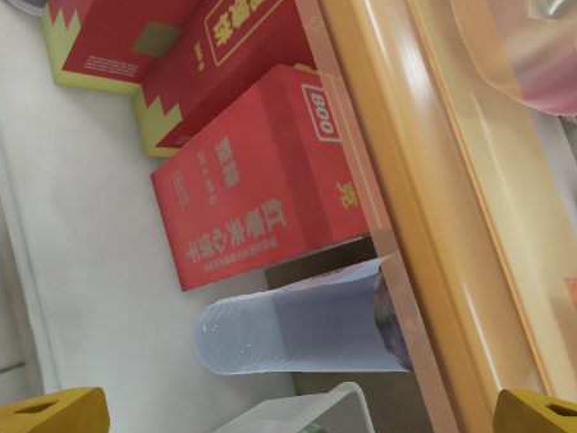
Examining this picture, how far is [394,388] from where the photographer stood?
340 millimetres

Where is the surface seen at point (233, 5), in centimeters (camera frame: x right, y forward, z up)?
(-3.9, 27.8, 15.7)

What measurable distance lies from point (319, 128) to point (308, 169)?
0.038 meters

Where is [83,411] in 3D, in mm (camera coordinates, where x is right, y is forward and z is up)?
(-44, 82, -43)

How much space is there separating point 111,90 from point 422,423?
17.62 inches

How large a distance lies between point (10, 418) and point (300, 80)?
0.244m

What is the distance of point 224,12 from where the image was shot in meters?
0.286

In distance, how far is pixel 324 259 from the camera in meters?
0.390

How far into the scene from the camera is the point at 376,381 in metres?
0.354

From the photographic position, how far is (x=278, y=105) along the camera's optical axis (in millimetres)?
258

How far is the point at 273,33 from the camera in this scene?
0.255 m

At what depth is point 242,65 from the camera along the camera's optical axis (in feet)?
0.928

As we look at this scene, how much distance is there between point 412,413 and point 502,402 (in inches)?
11.48

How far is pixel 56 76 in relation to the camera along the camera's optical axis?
13.94 inches

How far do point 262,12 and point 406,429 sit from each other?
376 mm

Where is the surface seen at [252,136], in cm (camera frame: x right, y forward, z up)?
(-2.5, 28.0, 6.0)

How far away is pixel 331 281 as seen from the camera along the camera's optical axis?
258 mm
